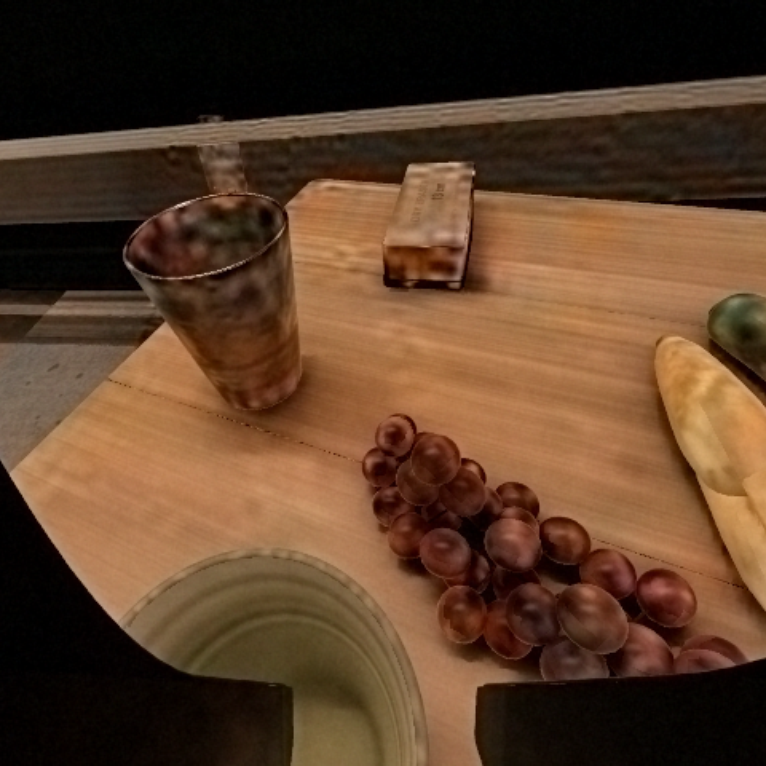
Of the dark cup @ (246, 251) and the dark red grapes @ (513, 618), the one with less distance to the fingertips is the dark red grapes.
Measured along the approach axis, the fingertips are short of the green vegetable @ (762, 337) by 143mm.
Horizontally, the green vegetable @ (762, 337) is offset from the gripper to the right.
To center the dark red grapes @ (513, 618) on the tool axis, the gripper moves 47mm to the right and 21mm down.
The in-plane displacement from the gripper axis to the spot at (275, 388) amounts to 44mm to the left and 36mm up.
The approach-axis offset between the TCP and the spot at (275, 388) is 168mm.
